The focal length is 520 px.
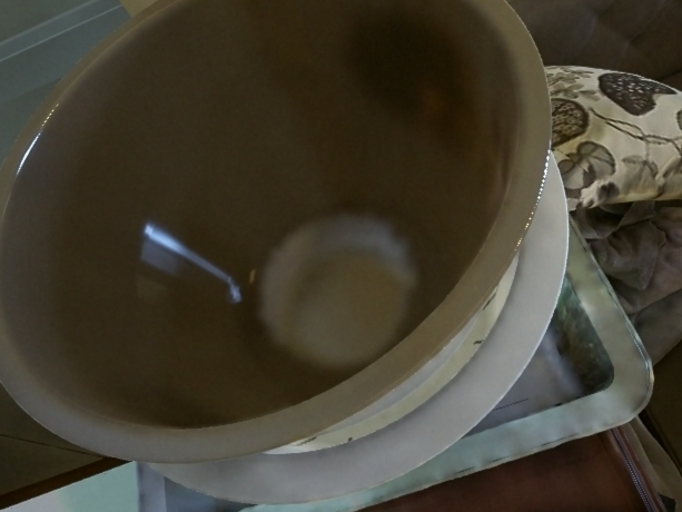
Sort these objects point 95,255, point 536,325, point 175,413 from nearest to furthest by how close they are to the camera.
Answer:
point 536,325 → point 175,413 → point 95,255

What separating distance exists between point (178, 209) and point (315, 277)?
0.342ft

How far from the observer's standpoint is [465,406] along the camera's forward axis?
0.676ft

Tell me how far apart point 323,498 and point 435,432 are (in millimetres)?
51

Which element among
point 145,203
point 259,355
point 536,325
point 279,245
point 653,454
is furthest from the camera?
point 653,454

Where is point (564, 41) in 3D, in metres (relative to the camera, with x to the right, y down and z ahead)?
(0.449, -0.430, 1.046)

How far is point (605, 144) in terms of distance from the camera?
2.309ft

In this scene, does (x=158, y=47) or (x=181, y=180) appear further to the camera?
(x=181, y=180)

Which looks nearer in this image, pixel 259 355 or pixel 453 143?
pixel 453 143

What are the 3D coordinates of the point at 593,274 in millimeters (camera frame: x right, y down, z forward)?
(151, 11, 310)

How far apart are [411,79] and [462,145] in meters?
0.046

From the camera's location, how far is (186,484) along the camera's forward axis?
0.735 feet

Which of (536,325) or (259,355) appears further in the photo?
(259,355)

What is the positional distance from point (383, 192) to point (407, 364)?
0.740 feet

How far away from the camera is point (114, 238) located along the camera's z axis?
0.295m

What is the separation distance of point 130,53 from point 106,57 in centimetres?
1.3

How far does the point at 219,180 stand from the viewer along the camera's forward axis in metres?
0.346

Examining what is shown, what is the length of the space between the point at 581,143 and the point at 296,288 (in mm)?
522

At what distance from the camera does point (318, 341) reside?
1.147ft

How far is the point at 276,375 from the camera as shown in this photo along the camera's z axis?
1.096 ft

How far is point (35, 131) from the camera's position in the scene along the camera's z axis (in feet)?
0.838

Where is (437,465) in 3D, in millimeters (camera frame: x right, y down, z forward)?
(54, 117, 291)

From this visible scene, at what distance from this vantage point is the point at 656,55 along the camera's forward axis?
44.28 inches
